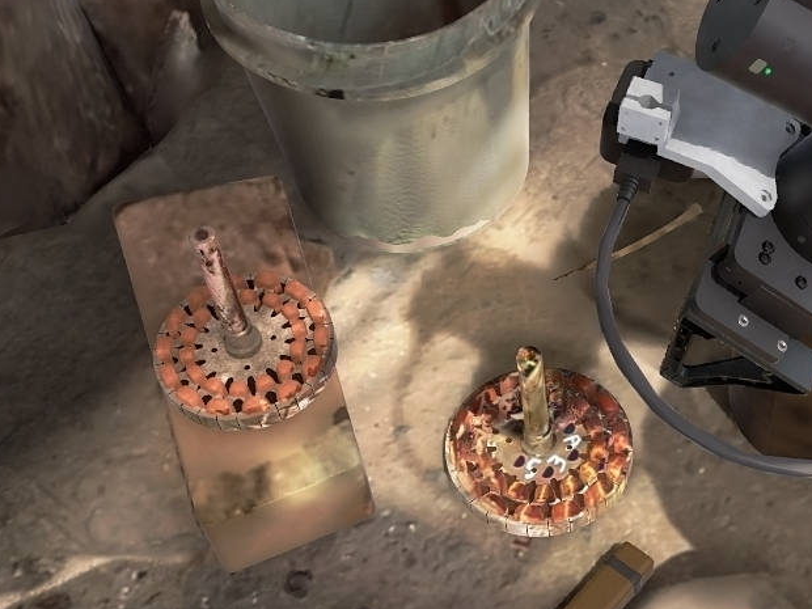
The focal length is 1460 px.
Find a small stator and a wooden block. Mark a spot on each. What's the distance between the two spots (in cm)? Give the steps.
Small stator: at (575, 456), depth ≈ 103.0 cm
Wooden block: at (239, 515), depth ≈ 95.1 cm
Gap across the image ≈ 22.2 cm
Depth gap = 103.0 − 95.1 = 7.9 cm
Distance = √(gap across the image² + depth gap²) = √(22.2² + 7.9²) = 23.6 cm
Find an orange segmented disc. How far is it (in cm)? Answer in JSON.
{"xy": [252, 347], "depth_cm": 99.5}
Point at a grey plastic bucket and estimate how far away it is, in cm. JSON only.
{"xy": [432, 37], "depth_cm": 94.8}
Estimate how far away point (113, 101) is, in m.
1.177
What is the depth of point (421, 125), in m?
1.021
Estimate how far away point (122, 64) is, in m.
1.178
